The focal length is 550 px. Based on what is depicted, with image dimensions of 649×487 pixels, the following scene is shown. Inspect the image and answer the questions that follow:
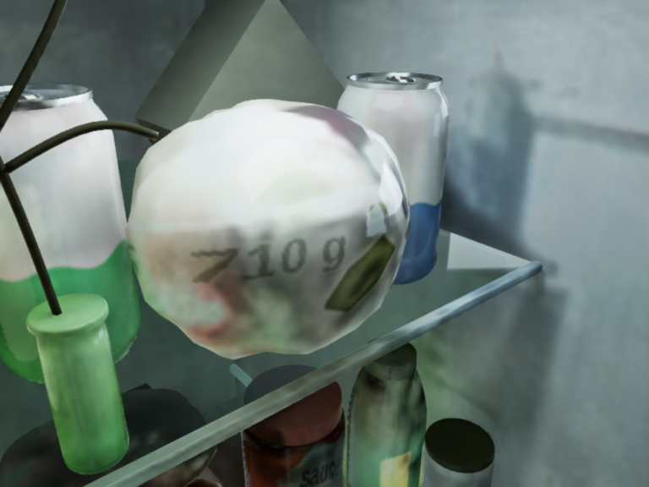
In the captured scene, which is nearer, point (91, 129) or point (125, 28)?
point (91, 129)

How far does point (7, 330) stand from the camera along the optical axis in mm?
233

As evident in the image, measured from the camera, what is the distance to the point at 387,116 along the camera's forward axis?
0.952ft

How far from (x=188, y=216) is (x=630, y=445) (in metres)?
0.32

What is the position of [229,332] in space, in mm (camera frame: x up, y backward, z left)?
(-36, -220, 38)

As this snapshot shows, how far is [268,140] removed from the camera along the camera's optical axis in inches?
8.41

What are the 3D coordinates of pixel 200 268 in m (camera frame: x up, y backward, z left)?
(-0.010, -0.208, 0.047)

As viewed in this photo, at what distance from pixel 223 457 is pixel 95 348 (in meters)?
0.33

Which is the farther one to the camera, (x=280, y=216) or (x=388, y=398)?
(x=388, y=398)

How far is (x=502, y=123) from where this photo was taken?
36.4 centimetres

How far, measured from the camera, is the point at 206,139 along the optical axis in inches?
8.97

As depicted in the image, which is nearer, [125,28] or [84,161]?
[84,161]

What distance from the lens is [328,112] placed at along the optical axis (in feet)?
0.78

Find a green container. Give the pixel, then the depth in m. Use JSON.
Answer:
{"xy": [83, 388], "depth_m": 0.188}

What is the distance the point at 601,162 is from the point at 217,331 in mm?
244

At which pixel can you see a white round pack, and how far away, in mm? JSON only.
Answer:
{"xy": [281, 262], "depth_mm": 202}

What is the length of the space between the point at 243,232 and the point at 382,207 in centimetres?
5.9

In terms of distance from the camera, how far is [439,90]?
303 millimetres

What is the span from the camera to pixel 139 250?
0.765 feet
